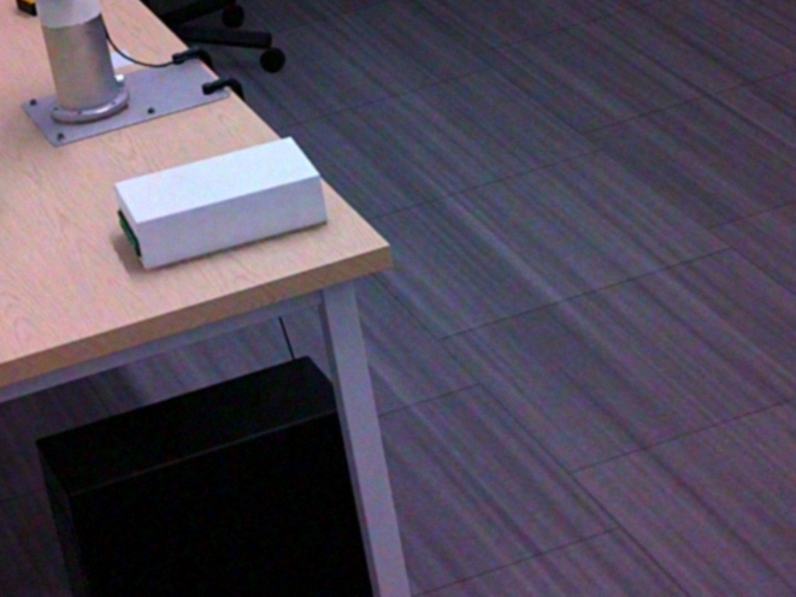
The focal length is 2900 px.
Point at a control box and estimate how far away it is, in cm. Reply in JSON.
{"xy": [249, 183], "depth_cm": 398.7}
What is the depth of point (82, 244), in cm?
408.7
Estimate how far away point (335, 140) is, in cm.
626.9
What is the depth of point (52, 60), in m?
4.500
